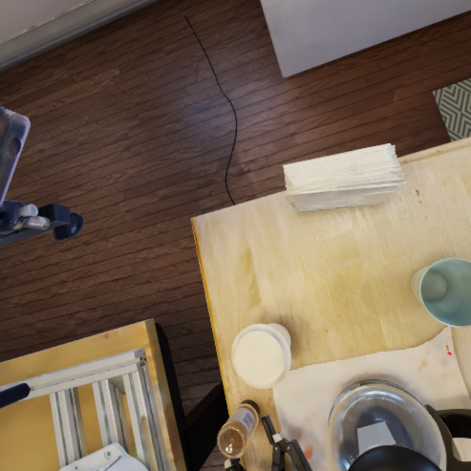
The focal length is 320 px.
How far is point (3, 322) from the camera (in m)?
1.78
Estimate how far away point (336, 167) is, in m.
0.42
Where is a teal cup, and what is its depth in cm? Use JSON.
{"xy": [449, 284], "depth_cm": 51.2}
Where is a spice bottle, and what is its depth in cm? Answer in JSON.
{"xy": [242, 418], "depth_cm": 50.4}
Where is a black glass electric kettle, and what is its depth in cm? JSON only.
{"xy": [399, 460], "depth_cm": 32.9}
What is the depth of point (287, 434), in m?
0.55
